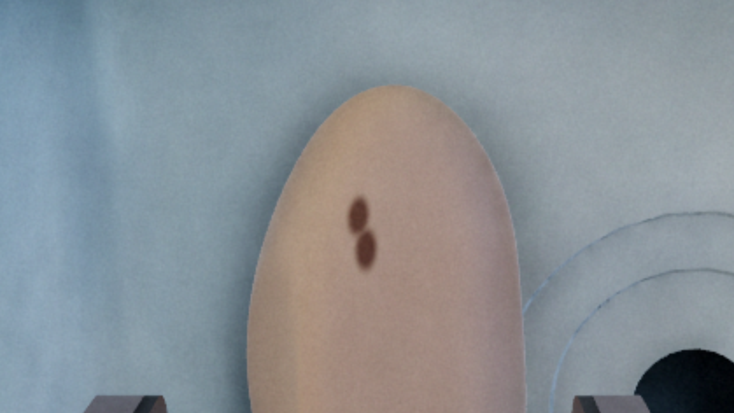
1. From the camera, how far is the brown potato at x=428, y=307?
180 mm, roughly.
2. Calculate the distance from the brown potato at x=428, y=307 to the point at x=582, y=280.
They're about 35 mm apart.
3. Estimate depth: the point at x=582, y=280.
207 mm, roughly.
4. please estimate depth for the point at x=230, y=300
Estimated at 208 mm.
